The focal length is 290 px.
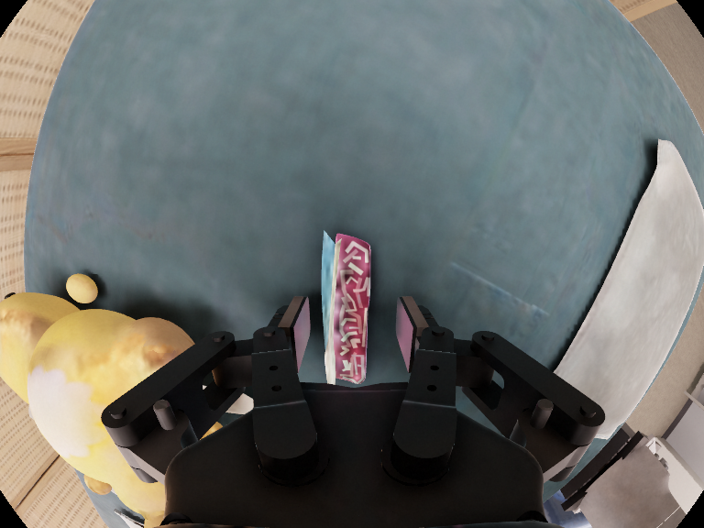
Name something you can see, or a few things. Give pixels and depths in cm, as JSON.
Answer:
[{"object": "grey bag", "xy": [661, 271], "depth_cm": 13.3}]

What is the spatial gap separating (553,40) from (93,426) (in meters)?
0.330

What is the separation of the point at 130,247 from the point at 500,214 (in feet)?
0.750

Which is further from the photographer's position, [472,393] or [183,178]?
[183,178]

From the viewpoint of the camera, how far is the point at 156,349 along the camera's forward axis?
0.340 feet

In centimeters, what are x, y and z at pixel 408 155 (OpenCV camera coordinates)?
(2.9, -5.5, 13.8)

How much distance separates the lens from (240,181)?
141 mm

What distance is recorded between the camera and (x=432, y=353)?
0.080 m

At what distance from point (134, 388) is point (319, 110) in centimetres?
14.2

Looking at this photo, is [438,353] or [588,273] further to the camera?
[588,273]

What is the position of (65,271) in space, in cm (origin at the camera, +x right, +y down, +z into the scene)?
(-23.7, 0.6, 15.4)

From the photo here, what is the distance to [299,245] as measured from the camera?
0.493 ft

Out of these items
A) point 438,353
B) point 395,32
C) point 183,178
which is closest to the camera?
point 438,353

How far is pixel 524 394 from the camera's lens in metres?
0.069

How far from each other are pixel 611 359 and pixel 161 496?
0.304 metres

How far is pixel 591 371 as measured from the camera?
15.6 cm

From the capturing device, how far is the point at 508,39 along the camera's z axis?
11.7cm

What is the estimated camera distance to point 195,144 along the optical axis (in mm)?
135
